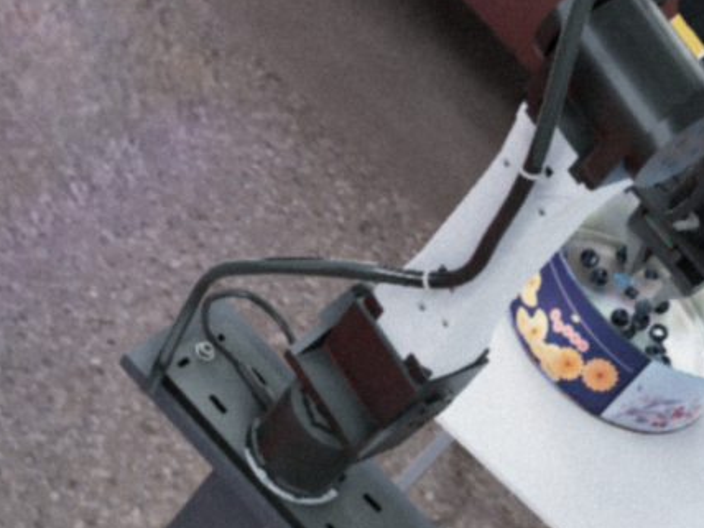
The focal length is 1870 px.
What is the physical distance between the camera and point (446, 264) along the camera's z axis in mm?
1029

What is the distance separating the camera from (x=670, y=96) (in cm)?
90.0

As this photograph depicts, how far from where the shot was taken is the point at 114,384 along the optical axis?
6.087 ft

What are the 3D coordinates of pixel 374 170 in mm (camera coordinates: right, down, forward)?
(27, -111, 2227)

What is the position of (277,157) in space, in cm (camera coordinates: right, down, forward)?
(-8.6, -12.3, 216.5)

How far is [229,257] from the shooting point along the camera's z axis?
2033 mm

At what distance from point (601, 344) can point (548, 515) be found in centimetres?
13.3

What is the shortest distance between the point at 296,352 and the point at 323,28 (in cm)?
125.5

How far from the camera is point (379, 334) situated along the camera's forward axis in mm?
1079

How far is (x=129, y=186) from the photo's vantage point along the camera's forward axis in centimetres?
203.1

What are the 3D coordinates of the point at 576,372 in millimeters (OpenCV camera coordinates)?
(164, 79, 1355)

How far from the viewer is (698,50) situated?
1.729 metres

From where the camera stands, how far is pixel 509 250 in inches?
39.18

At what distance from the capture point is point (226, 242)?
2.045 meters
